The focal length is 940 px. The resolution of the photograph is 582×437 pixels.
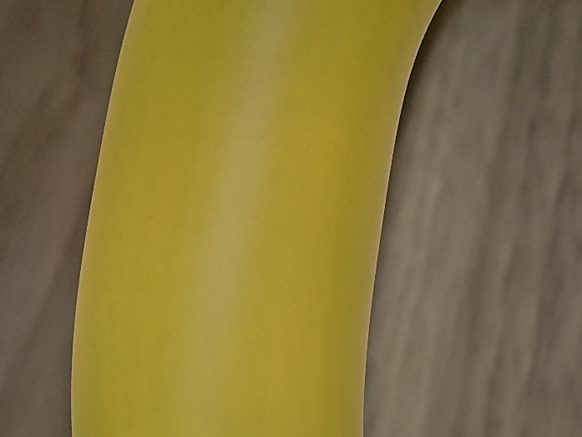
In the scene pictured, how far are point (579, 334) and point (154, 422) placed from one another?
0.06m

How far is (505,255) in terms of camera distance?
0.13m

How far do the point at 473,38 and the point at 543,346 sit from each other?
1.73 inches

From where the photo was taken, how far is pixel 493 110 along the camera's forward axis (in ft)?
0.43

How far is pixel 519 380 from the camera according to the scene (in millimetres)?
124

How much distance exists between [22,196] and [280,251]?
5.0cm

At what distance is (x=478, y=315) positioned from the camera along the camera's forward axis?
0.13 meters

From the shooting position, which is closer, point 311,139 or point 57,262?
point 311,139

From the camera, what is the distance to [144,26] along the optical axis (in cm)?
10.0

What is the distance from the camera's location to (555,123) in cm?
13.1

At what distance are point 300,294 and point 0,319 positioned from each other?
51mm

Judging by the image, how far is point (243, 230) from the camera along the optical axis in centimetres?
9.2

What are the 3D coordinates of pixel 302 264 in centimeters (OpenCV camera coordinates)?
(0.1, 0.5, 9.3)

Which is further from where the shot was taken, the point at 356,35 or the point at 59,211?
the point at 59,211

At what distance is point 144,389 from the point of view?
0.296ft

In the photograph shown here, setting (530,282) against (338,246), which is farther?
(530,282)

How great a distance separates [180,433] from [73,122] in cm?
5.6

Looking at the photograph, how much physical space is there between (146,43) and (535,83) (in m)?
0.06

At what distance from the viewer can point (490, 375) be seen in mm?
124

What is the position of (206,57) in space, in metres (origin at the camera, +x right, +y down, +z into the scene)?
(-0.009, -0.017, 0.096)

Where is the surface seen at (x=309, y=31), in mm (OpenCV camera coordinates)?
(2, -19, 96)
